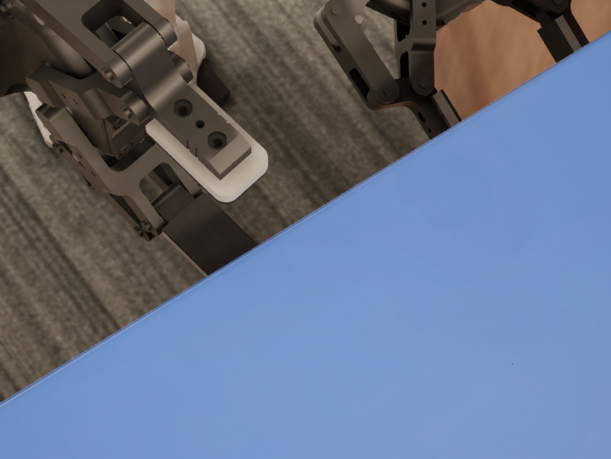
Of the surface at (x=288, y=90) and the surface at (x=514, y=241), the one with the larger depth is the surface at (x=288, y=90).
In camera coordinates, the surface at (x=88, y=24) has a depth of 49.7cm.
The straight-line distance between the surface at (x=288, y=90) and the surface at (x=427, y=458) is 109.2cm.
